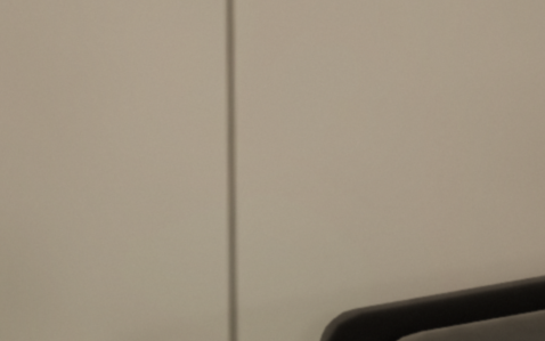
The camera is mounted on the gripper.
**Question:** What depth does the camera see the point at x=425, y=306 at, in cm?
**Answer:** About 58.5 cm from the camera.

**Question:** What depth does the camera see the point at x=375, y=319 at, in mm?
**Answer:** About 579 mm.

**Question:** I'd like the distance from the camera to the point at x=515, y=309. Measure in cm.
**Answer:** The depth is 57.7 cm.

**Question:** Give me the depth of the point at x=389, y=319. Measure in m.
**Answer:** 0.578 m from the camera.

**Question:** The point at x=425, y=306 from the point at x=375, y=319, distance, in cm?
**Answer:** They're about 2.8 cm apart.

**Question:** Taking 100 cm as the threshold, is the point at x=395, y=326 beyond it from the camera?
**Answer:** No.

